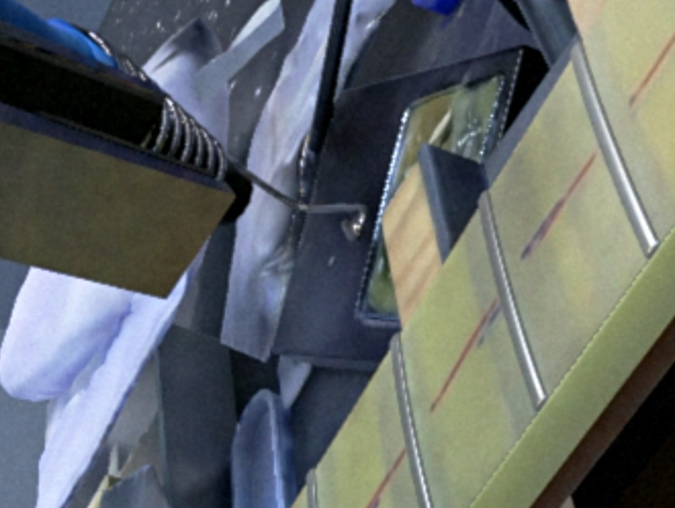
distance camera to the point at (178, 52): 59.8 centimetres
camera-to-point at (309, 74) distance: 59.6 centimetres
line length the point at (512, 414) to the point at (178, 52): 36.7 centimetres
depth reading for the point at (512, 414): 25.0 centimetres
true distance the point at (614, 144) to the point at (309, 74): 36.0 centimetres
